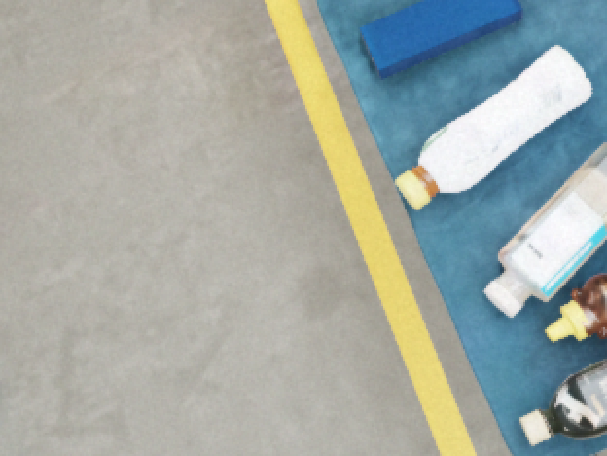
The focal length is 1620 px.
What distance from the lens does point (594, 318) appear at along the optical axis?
1.605 meters

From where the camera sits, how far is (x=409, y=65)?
5.658 ft

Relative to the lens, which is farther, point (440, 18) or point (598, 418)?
point (440, 18)

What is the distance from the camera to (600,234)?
162.2 centimetres

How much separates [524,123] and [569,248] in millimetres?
137

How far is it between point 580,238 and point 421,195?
0.168m

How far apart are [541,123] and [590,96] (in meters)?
0.063

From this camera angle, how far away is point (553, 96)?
64.83 inches

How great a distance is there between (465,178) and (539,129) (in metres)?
0.096

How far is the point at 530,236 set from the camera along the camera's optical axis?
5.322 ft

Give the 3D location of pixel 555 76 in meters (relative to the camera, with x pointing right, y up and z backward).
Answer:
(0.257, 0.154, -1.647)

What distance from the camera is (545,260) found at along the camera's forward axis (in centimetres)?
161.4

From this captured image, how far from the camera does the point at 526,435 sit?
63.31 inches

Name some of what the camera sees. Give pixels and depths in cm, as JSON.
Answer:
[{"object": "white bottle", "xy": [483, 137], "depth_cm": 164.2}, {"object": "dark blue box", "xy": [485, 2], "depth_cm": 170.5}, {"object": "clear bottle", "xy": [596, 190], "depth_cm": 162.4}]

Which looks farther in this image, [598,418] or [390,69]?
[390,69]

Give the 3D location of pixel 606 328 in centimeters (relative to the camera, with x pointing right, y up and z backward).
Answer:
(30.3, -10.0, -161.2)

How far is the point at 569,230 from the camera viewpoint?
63.71 inches
